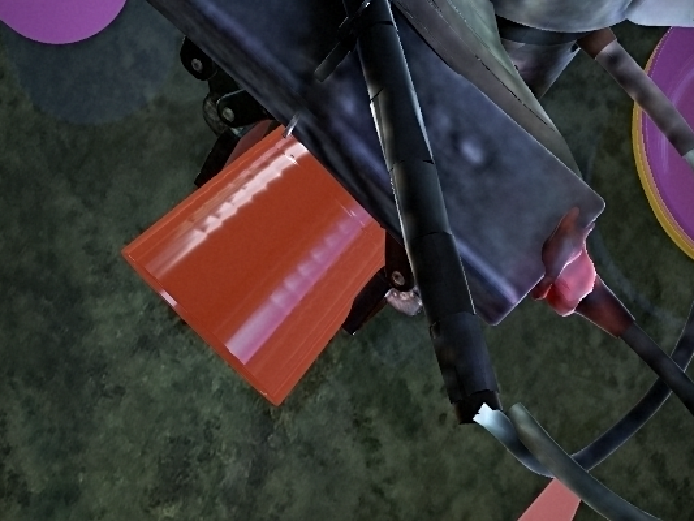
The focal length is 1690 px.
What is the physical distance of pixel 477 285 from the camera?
1.327ft

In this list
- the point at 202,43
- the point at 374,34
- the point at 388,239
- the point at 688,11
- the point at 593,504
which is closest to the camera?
the point at 593,504

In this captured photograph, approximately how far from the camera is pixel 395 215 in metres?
0.41

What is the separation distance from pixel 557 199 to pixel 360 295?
0.17 metres

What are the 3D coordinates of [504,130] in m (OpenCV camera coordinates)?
(0.038, -0.032, 0.412)

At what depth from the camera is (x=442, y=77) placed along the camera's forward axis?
0.41 m

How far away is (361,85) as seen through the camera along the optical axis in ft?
1.34

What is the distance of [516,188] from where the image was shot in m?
0.41

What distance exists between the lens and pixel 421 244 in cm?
36.9

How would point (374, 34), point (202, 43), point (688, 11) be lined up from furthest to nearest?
point (688, 11)
point (202, 43)
point (374, 34)

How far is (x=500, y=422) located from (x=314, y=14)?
11.7 centimetres

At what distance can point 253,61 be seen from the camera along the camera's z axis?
410 millimetres

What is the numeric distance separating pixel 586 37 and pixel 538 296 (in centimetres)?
9.3

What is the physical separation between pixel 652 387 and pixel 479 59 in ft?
0.30

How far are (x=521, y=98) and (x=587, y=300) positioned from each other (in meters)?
0.05

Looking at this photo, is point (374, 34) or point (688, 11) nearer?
point (374, 34)

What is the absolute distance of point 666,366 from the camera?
0.41 m

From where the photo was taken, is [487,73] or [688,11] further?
[688,11]

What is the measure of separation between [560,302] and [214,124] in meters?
0.20

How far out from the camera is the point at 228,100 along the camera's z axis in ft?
1.83

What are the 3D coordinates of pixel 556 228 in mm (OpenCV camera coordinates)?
(50, -8, 405)

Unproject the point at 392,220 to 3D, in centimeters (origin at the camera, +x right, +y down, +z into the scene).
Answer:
(1.1, -1.0, 41.3)

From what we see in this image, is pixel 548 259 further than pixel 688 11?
No
